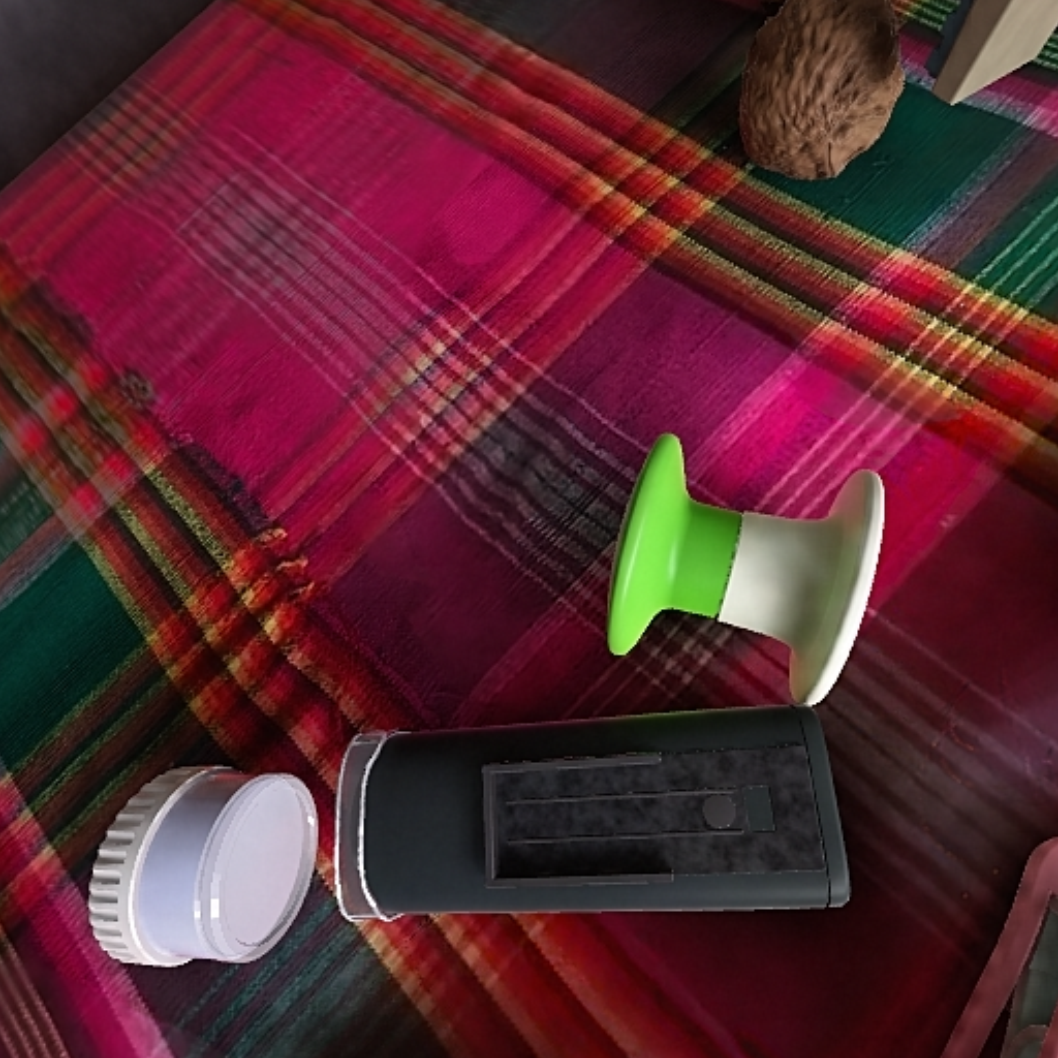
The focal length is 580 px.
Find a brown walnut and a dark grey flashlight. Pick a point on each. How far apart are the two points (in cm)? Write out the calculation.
Brown walnut: at (852, 73), depth ≈ 10.0 cm
Dark grey flashlight: at (434, 821), depth ≈ 8.0 cm
Offset across the image ≈ 14.0 cm
Depth offset = 10.0 - 8.0 = 2.0 cm
Straight-line distance = sqrt(offset across the image^2 + depth offset^2) = sqrt(14.0^2 + 2.0^2) = 14.1 cm
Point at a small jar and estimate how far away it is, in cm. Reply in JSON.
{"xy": [201, 891], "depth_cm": 7.8}
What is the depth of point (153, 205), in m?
0.159
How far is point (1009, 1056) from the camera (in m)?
0.074
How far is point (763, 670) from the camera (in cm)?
10.0
